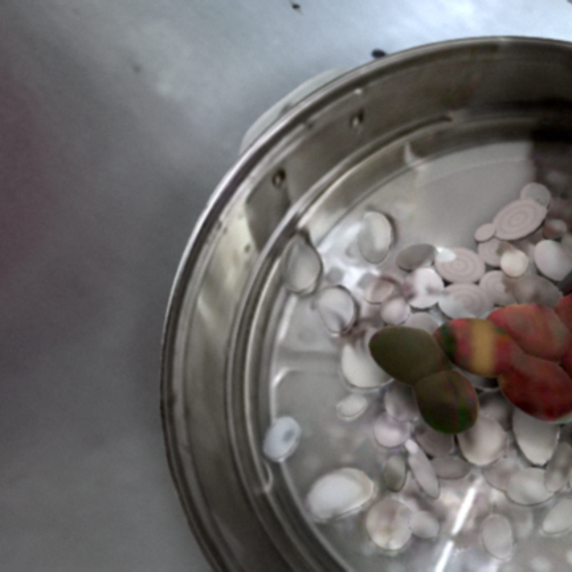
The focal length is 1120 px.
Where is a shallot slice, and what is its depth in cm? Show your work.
Pixel: (336, 502)
Edge pixels: (308, 508), (369, 477)
Size in pixels = sqrt((369 - 308)^2 + (508 - 477)^2) = 68 px
True size ≈ 3.0 cm
Distance = focal length * true size / size in pixels = 1120 * 3.0 / 68 = 49.4 cm
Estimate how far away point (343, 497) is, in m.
0.497
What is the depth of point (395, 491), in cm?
49.4
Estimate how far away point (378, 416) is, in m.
0.509
